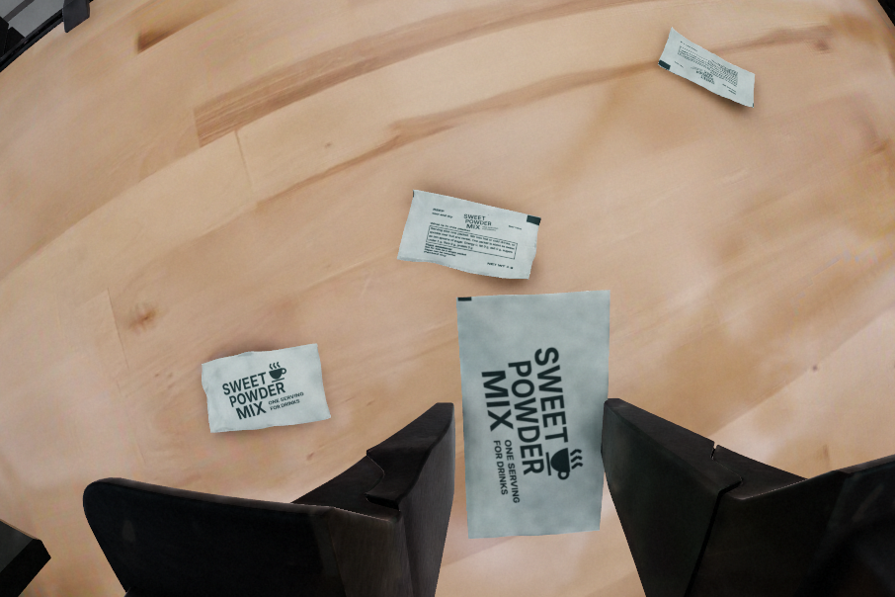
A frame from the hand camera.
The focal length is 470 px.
7 cm: is the sweetener packet at <535, 450> wider than that? Reply YES or NO.
Answer: NO.
distance from the white sweetener packet at <728, 76> to the sweetener packet at <535, 450>? Use centimetres.
Answer: 24.7 cm.
